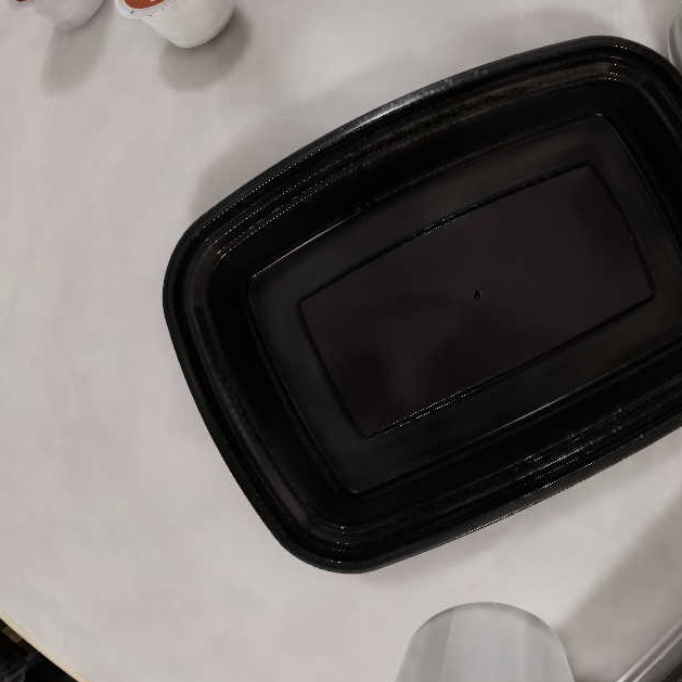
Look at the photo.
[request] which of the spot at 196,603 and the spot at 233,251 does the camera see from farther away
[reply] The spot at 196,603.
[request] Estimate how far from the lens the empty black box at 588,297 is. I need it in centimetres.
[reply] 18.6 cm.
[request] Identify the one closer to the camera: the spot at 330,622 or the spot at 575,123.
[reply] The spot at 575,123.
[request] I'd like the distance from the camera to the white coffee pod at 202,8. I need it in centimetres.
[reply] 21.0 cm.
